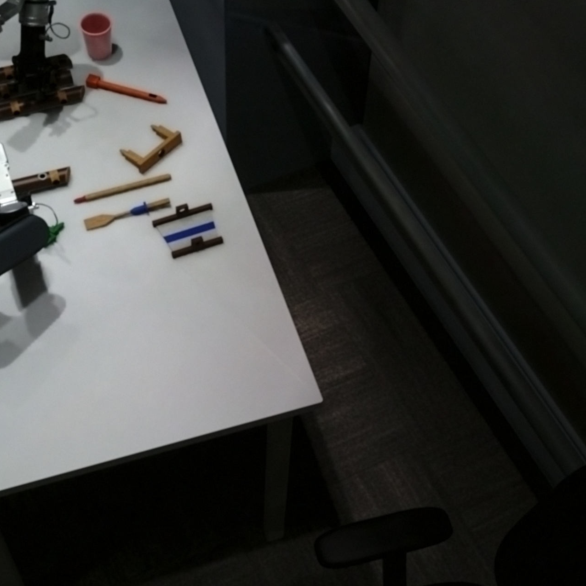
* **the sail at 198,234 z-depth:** 7.5 ft
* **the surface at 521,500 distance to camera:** 9.2 ft
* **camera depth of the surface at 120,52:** 8.3 ft
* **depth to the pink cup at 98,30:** 8.3 ft
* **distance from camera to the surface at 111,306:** 7.1 ft
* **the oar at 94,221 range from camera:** 7.5 ft
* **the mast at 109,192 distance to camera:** 7.6 ft
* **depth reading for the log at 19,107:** 7.9 ft
